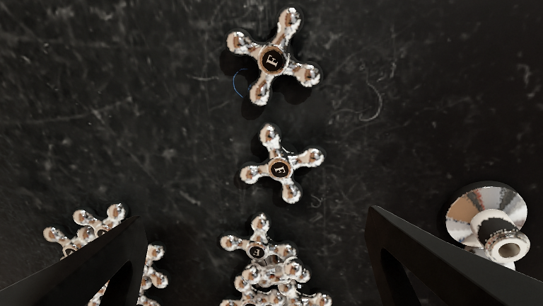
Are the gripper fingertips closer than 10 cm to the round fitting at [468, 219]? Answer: No
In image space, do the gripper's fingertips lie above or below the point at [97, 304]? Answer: Above
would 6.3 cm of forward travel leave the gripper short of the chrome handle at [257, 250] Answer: Yes
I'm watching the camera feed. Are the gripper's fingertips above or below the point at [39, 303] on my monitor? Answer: Above
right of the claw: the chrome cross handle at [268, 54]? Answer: Yes
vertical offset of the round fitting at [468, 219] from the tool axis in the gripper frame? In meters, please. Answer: down 0.084
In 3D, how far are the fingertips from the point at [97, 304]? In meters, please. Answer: 0.309
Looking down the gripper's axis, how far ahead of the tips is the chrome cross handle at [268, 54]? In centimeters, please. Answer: 11.5
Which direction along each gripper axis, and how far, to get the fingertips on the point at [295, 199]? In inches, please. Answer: right 1.2, then down 2.8, then forward 4.2
